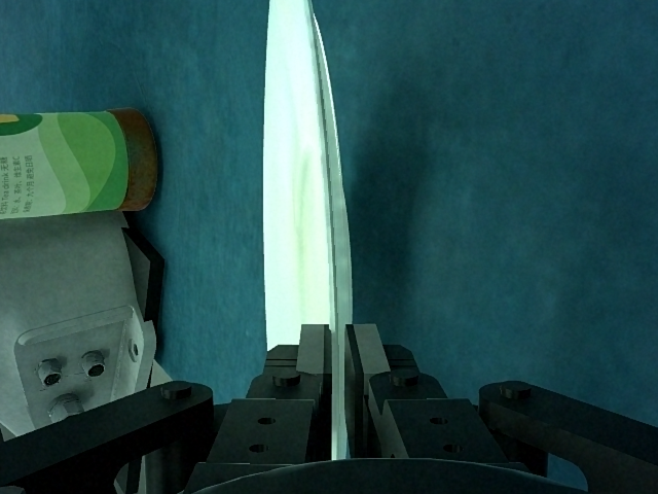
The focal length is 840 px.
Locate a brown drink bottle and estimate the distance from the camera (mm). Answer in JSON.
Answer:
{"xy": [122, 162], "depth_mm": 526}

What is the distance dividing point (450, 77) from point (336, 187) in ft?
0.461

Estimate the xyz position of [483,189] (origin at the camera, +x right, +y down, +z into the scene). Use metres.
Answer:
(0.058, -0.021, 0.316)

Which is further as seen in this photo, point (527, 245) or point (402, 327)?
point (402, 327)

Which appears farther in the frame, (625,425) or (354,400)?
(354,400)

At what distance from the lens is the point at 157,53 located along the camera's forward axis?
528 mm

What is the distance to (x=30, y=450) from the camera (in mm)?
117

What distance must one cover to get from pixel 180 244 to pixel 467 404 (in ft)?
1.405

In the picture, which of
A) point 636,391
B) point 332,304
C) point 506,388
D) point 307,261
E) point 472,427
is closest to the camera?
point 472,427

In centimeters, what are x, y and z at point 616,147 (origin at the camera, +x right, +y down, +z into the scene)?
(9.1, -3.1, 26.7)

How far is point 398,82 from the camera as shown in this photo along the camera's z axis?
13.68 inches

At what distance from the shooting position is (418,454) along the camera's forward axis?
10.5 cm

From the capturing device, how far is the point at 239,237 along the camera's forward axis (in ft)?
1.544

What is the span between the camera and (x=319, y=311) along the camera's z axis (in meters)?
0.295

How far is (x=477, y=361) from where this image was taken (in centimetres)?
32.9

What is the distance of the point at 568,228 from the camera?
28.6 cm

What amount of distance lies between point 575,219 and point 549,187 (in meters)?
0.015

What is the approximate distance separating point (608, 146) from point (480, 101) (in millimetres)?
58
